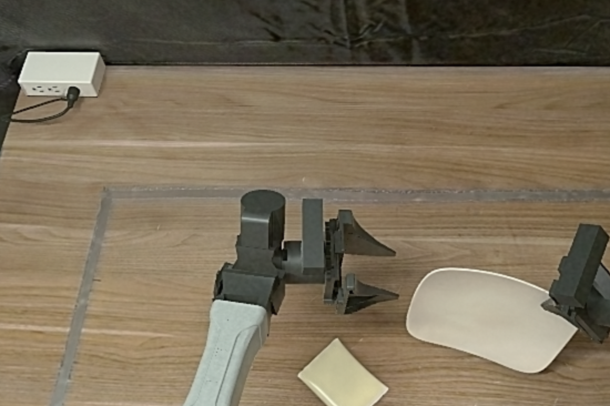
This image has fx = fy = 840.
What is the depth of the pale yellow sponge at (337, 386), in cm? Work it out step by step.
Physical size: about 7.6 cm
Edges: (323, 401), (361, 363)
Size in pixels = sqrt((361 - 323)^2 + (401 - 363)^2) = 54 px
Distance = focal length * physical size / size in pixels = 840 * 7.6 / 54 = 118.2 cm
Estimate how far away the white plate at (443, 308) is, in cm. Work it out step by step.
Physical size: about 21.3 cm
Edges: (414, 291), (568, 341)
Size in pixels = sqrt((568 - 414)^2 + (341 - 291)^2) = 162 px
Distance = focal length * physical size / size in pixels = 840 * 21.3 / 162 = 110.4 cm
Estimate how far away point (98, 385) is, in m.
1.252
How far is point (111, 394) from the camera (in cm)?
124.3
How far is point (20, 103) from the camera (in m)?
1.565
